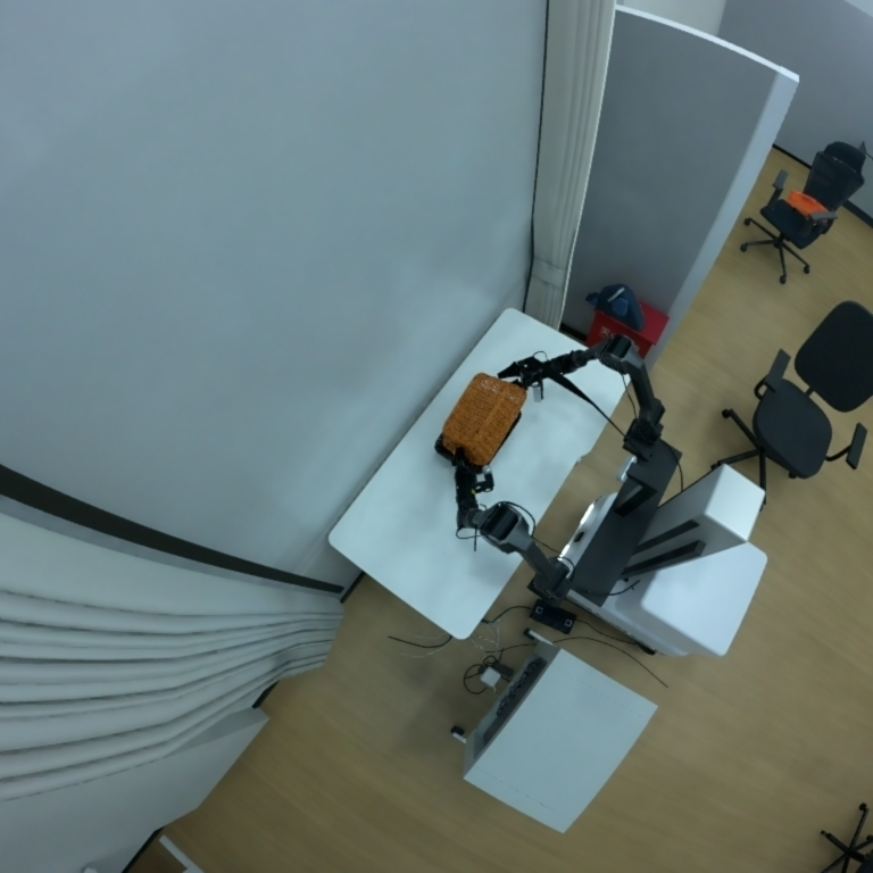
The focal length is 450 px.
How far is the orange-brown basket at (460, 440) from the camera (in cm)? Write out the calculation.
Real size ≈ 18.6 cm
Opposite edges: (457, 402), (506, 432)
Apparent size = √((506 − 457)² + (432 − 402)²) = 57 px
Distance from the camera = focal length × real size ÷ apparent size = 450 × 18.6 ÷ 57 = 146.8 cm
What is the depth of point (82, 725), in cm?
46.0
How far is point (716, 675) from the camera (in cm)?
181.4
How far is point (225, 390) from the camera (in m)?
0.78
